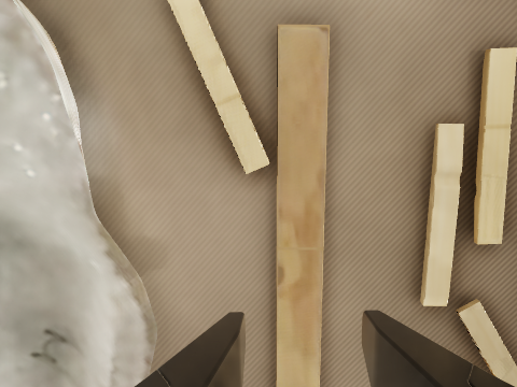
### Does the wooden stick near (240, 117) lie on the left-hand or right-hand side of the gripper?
left

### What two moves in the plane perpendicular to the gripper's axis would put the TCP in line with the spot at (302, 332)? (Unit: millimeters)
4 millimeters right / 34 millimeters down

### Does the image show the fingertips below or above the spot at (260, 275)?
below

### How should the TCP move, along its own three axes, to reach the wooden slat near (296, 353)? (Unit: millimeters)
1 millimeter right / 44 millimeters down / 56 millimeters forward

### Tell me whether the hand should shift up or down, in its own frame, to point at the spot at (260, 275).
down

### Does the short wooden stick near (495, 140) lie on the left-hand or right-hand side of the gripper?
right

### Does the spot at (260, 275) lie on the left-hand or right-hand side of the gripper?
left

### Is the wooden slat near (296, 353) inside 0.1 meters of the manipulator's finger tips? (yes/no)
yes

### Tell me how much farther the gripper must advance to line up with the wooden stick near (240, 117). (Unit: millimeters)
55 millimeters

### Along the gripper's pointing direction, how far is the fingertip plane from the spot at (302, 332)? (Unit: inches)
2.2 inches

